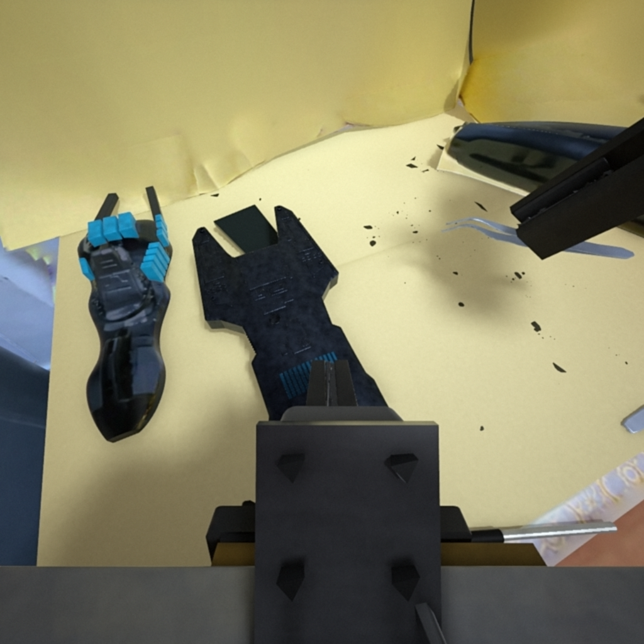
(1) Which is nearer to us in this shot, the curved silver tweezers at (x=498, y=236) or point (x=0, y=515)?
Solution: The curved silver tweezers at (x=498, y=236)
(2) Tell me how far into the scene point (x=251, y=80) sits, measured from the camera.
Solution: Approximately 323mm
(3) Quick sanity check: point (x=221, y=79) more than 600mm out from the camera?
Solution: No
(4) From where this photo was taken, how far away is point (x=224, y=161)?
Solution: Approximately 342mm
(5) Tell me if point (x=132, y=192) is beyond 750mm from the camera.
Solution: No
